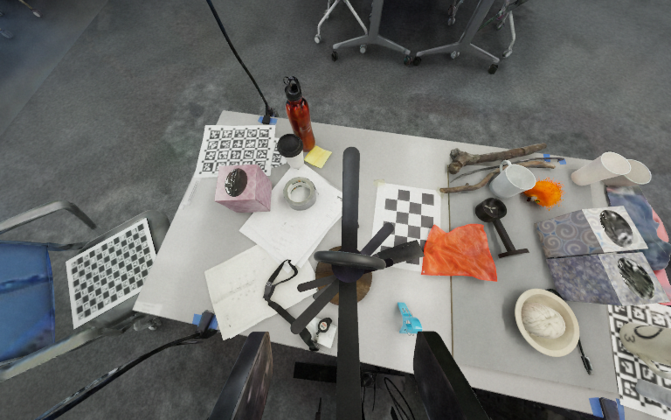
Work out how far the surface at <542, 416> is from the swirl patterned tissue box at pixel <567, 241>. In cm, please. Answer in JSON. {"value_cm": 68.5}
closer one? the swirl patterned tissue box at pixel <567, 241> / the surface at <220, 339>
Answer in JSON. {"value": "swirl patterned tissue box at pixel <567, 241>"}
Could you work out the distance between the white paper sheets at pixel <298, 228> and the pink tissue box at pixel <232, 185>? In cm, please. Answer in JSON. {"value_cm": 22.8}
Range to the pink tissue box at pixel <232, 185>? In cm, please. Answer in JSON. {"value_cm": 54.9}
